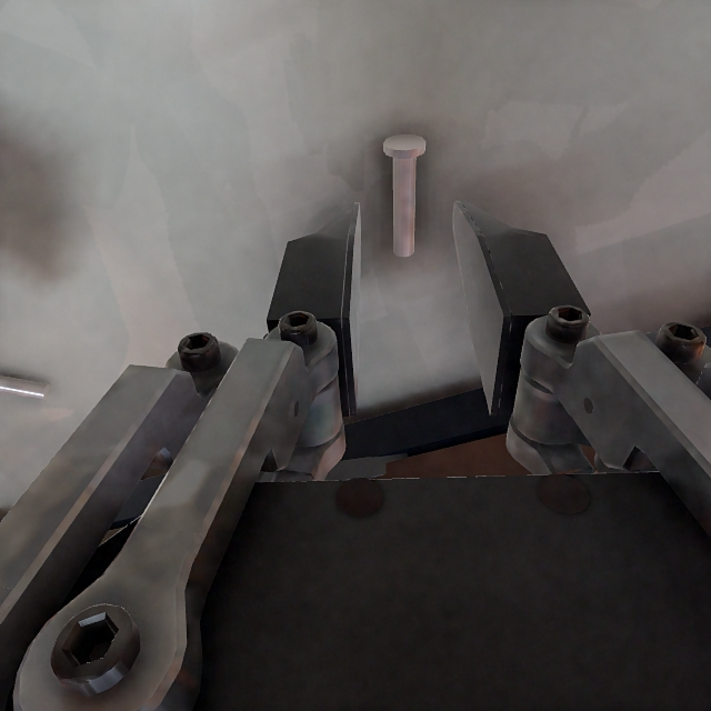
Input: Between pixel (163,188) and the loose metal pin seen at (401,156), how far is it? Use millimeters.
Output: 63 millimetres.
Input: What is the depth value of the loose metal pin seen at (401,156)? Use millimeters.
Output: 126 millimetres.
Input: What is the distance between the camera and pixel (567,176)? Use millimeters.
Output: 138 millimetres.
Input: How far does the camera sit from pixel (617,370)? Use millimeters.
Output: 57 millimetres.
